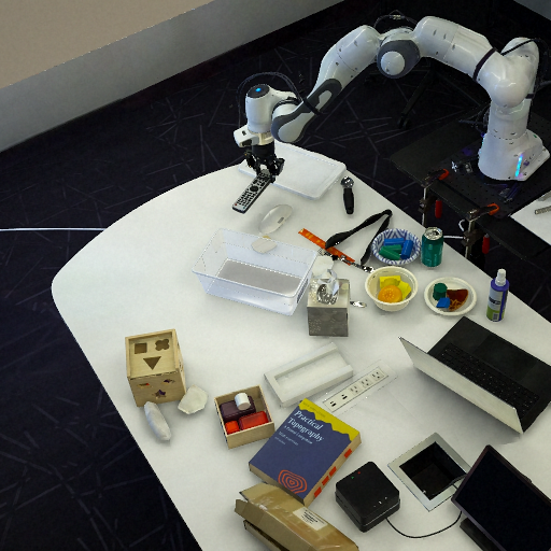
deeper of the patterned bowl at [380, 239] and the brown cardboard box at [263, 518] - The patterned bowl.
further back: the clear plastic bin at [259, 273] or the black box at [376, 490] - The clear plastic bin.
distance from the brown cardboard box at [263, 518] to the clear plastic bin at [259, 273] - 3 ft.
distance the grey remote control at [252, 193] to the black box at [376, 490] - 4 ft.
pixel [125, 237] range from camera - 10 ft.
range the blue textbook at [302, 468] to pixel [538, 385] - 2 ft.
